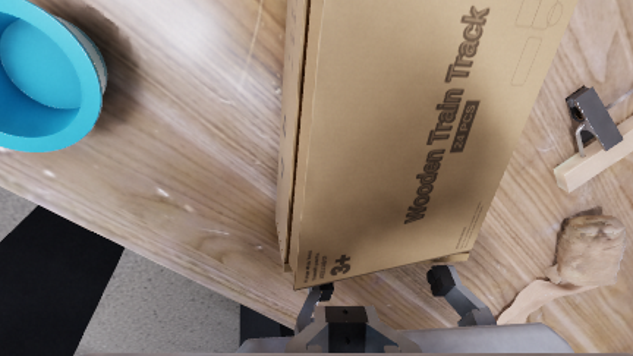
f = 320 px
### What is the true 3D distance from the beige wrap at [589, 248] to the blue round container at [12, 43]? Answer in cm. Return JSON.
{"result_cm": 49.0}

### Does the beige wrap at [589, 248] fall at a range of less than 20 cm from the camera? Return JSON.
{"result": false}

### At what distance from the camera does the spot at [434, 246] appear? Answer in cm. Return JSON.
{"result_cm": 22.1}

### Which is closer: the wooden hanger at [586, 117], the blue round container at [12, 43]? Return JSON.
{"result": "blue round container"}

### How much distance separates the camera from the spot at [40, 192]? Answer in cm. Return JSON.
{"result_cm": 22.0}

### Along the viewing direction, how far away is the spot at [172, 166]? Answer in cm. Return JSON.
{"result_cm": 23.1}

